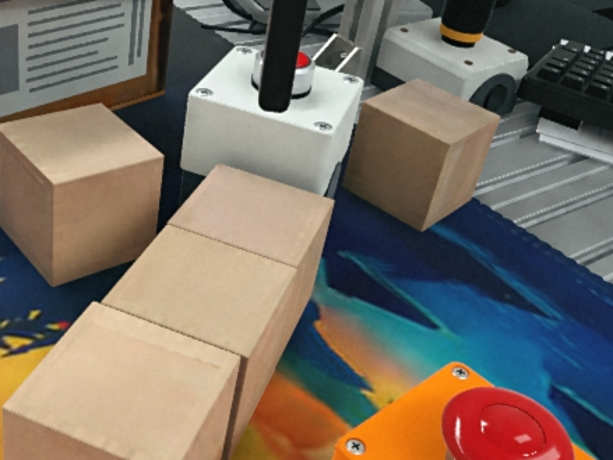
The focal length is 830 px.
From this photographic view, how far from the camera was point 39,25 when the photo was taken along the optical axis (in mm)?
455

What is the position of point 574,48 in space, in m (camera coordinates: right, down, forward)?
(0.214, -0.145, 0.689)

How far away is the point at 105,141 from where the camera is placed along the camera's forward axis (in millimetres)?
389

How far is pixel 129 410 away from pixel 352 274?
0.658 ft

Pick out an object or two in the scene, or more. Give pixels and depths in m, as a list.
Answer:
- wooden block (67, 200): 0.362 m

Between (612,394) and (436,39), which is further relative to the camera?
(436,39)

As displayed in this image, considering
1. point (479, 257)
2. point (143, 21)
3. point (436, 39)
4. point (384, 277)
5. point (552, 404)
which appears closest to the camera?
point (552, 404)

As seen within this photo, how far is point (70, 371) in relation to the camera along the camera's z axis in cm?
26.6

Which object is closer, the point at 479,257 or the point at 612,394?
the point at 612,394

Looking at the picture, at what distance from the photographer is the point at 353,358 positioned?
1.267ft

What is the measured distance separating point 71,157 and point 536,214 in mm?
296

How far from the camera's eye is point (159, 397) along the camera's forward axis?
0.27 m

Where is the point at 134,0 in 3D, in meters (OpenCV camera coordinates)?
(-0.105, -0.141, 0.503)

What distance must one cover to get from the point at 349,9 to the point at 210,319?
38.5cm

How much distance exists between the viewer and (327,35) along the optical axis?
0.70 meters

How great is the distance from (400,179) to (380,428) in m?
0.23

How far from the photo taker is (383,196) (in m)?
0.49

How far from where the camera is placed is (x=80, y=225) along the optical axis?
1.232ft
